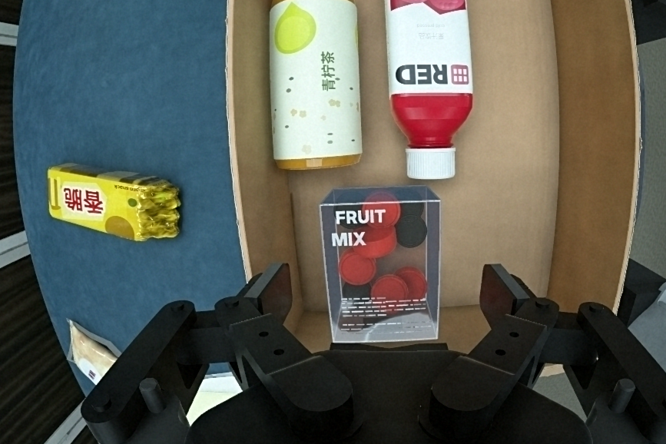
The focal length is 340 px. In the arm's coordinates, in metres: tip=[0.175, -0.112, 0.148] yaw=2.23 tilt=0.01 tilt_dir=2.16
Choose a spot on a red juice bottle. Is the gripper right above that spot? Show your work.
Red juice bottle: pixel (435, 14)
Where the gripper would land: (383, 231)
Gap right in the picture: about 0.036 m
Gap up in the picture: about 0.152 m
Picture right, in the arm's axes = (cos(yaw), sin(yaw)) = (cos(2.23), sin(2.23)) = (-0.612, 0.790)
Picture up, in the arm's axes = (-sin(yaw), cos(yaw)) = (-0.790, -0.612)
Move = gap right * picture right + gap up * picture up = 0.036 * (-0.612, 0.790) + 0.152 * (-0.790, -0.612) = (-0.142, -0.065) m
New position = tip + move = (0.175, -0.112) + (-0.142, -0.065) = (0.033, -0.177) m
Distance to move = sqrt((-0.142)^2 + (-0.065)^2) = 0.156 m
Lined up (within 0.02 m)? 0.156 >= 0.02, so no
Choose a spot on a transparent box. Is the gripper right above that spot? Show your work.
Transparent box: pixel (395, 304)
Where the gripper would land: (383, 231)
Gap right in the picture: about 0.010 m
Gap up in the picture: about -0.054 m
Picture right, in the arm's axes = (cos(yaw), sin(yaw)) = (cos(2.23), sin(2.23)) = (-0.612, 0.790)
Picture up, in the arm's axes = (-sin(yaw), cos(yaw)) = (-0.790, -0.612)
Move = gap right * picture right + gap up * picture up = 0.010 * (-0.612, 0.790) + (-0.054) * (-0.790, -0.612) = (0.037, 0.041) m
New position = tip + move = (0.175, -0.112) + (0.037, 0.041) = (0.212, -0.071) m
Distance to move = sqrt(0.037^2 + 0.041^2) = 0.055 m
Lined up (within 0.02 m)? 0.055 >= 0.02, so no
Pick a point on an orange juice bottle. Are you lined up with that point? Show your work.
Orange juice bottle: pixel (306, 68)
Where the gripper would land: (383, 231)
Gap right in the picture: about -0.051 m
Gap up in the picture: about 0.110 m
Picture right, in the arm's axes = (cos(yaw), sin(yaw)) = (cos(2.23), sin(2.23)) = (-0.612, 0.790)
Picture up, in the arm's axes = (-sin(yaw), cos(yaw)) = (-0.790, -0.612)
Move = gap right * picture right + gap up * picture up = -0.051 * (-0.612, 0.790) + 0.110 * (-0.790, -0.612) = (-0.056, -0.108) m
New position = tip + move = (0.175, -0.112) + (-0.056, -0.108) = (0.119, -0.220) m
Distance to move = sqrt((-0.056)^2 + (-0.108)^2) = 0.122 m
Lined up (within 0.02 m)? 0.122 >= 0.02, so no
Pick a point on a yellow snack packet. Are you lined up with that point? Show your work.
Yellow snack packet: pixel (149, 202)
Where the gripper would land: (383, 231)
Gap right in the picture: about -0.218 m
Gap up in the picture: about 0.014 m
Picture right, in the arm's axes = (cos(yaw), sin(yaw)) = (cos(2.23), sin(2.23)) = (-0.612, 0.790)
Picture up, in the arm's axes = (-sin(yaw), cos(yaw)) = (-0.790, -0.612)
Move = gap right * picture right + gap up * picture up = -0.218 * (-0.612, 0.790) + 0.014 * (-0.790, -0.612) = (0.122, -0.181) m
New position = tip + move = (0.175, -0.112) + (0.122, -0.181) = (0.297, -0.293) m
Distance to move = sqrt(0.122^2 + (-0.181)^2) = 0.218 m
Lined up (within 0.02 m)? 0.218 >= 0.02, so no
